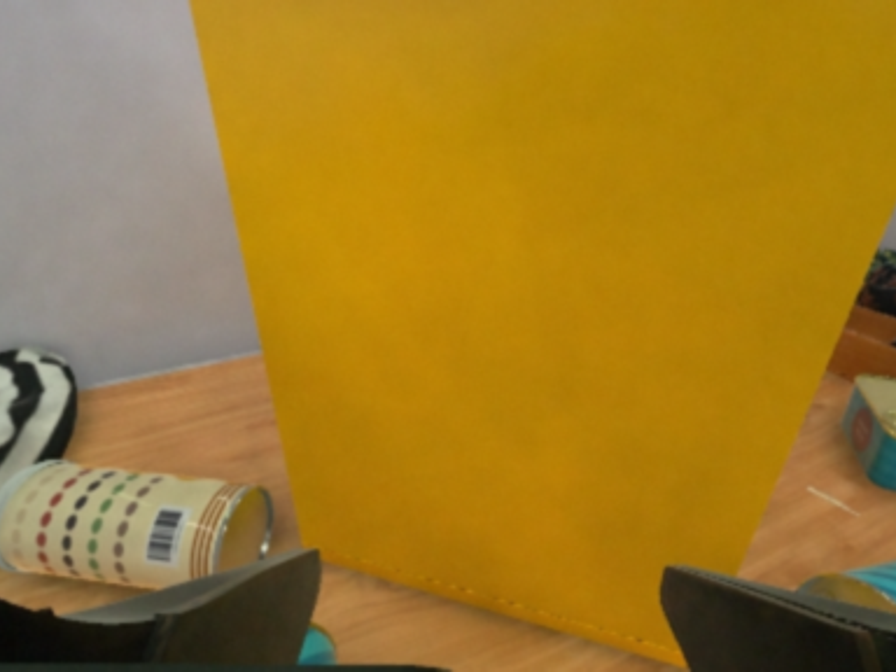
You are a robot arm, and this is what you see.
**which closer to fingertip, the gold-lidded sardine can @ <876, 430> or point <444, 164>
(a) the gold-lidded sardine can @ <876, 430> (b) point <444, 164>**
b

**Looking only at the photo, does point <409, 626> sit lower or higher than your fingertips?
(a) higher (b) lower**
b

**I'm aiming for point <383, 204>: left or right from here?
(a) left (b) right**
a

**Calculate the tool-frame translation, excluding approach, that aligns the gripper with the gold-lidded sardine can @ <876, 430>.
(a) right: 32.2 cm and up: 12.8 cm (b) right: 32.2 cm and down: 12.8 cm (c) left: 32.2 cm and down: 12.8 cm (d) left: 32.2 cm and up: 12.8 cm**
b

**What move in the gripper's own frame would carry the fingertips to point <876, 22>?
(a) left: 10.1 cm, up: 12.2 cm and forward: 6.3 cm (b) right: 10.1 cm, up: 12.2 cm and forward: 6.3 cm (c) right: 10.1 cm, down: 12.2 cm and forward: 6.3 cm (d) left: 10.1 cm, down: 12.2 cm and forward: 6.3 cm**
b

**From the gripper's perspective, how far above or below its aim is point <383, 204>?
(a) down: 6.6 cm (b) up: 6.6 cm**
b

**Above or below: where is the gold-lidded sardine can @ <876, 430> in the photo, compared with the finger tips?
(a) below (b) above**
b

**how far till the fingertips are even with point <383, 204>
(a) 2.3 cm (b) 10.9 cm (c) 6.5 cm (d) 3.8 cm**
b

